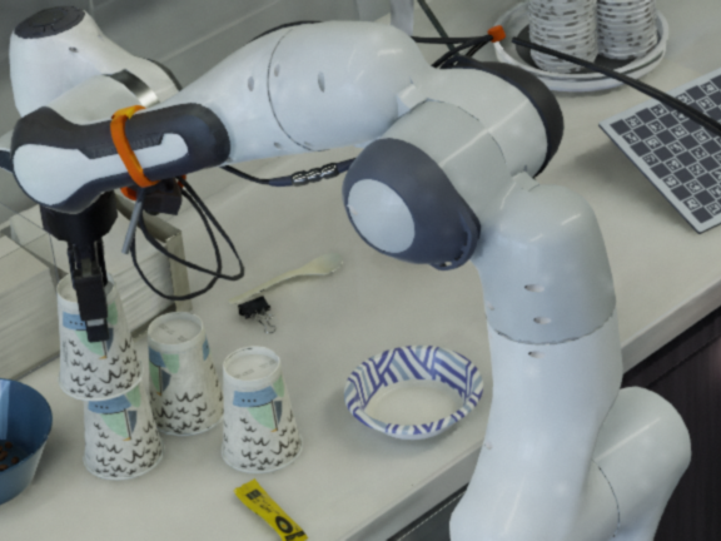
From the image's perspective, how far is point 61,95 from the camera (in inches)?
89.13

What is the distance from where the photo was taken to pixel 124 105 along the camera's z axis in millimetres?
2251

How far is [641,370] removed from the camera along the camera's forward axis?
2828 millimetres

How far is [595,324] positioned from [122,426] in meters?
0.725

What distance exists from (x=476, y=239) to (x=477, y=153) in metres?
0.071

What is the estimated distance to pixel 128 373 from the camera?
2.522 metres

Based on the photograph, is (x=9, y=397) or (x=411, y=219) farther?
(x=9, y=397)

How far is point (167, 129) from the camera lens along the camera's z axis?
6.972 ft

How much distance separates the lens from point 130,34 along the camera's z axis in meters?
2.883

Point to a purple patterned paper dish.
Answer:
[386,398]

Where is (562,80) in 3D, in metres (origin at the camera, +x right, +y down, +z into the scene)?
(0.260, -0.244, 3.166)

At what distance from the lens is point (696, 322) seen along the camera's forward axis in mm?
2872

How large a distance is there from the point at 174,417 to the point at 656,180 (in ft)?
2.225

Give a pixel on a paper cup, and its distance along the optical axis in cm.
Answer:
(128, 442), 260.3 cm

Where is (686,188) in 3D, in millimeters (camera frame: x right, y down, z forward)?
(391, -98, 2946)

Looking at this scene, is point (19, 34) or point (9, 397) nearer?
point (19, 34)

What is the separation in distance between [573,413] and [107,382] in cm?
62.6

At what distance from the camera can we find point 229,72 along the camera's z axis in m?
2.114

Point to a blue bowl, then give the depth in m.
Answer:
(4,406), 2.677 m

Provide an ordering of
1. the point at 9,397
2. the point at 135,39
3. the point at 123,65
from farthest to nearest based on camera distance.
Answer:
the point at 135,39 > the point at 9,397 > the point at 123,65
